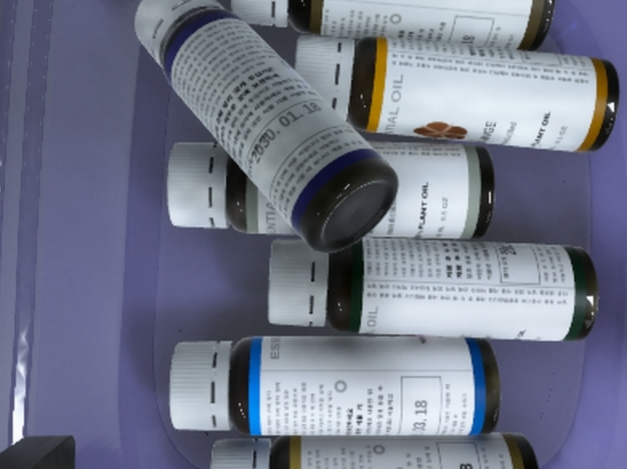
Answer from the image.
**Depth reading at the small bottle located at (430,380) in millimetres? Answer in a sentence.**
The depth at the small bottle located at (430,380) is 175 millimeters.

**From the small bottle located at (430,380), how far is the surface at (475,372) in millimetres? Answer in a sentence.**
The vector from the small bottle located at (430,380) to the surface at (475,372) has a length of 11 millimeters.

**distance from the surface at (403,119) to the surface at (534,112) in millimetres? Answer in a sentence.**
As the crow flies, the surface at (403,119) to the surface at (534,112) is 31 millimeters.

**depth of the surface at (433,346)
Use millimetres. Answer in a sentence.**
The distance from the camera to the surface at (433,346) is 181 millimeters.

